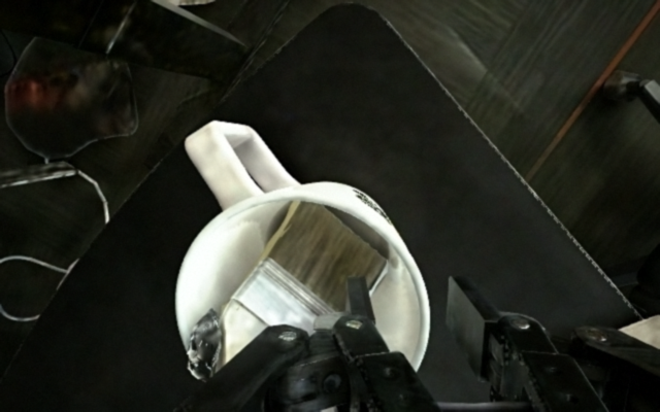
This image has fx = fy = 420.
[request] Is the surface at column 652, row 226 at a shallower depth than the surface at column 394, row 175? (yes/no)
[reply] No.
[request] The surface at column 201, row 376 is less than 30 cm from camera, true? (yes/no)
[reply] Yes.
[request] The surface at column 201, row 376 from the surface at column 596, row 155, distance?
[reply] 94 cm.
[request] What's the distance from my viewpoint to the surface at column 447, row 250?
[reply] 23 cm.
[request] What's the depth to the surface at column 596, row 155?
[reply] 87 cm.
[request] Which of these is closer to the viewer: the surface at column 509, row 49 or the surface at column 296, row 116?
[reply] The surface at column 296, row 116.
